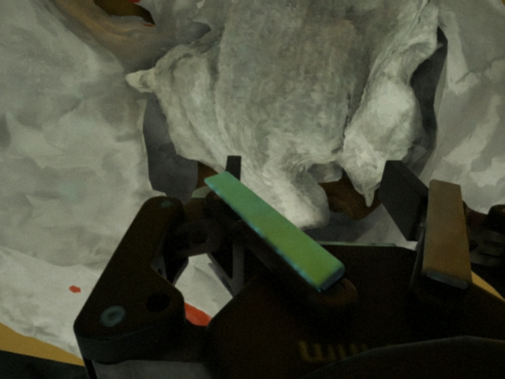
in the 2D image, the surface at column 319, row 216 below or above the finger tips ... below
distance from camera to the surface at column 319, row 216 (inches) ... 9.5
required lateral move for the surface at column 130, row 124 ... left
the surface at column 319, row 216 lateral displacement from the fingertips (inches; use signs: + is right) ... 0.8
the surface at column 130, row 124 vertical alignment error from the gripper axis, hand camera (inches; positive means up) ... 0.6
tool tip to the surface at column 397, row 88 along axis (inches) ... 2.9
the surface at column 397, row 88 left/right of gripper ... right
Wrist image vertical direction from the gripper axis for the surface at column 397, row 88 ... up
